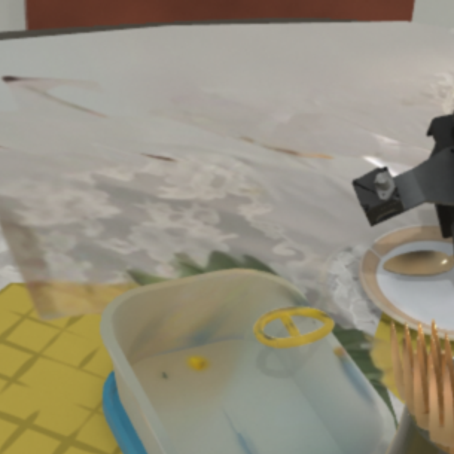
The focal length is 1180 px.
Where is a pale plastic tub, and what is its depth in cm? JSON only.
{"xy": [256, 347], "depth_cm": 76.3}
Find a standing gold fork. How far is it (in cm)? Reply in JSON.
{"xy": [438, 432], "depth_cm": 51.5}
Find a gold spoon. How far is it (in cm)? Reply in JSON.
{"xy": [416, 259], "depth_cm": 87.9}
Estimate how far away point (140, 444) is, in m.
0.703
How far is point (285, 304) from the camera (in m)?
0.744
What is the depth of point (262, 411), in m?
0.715
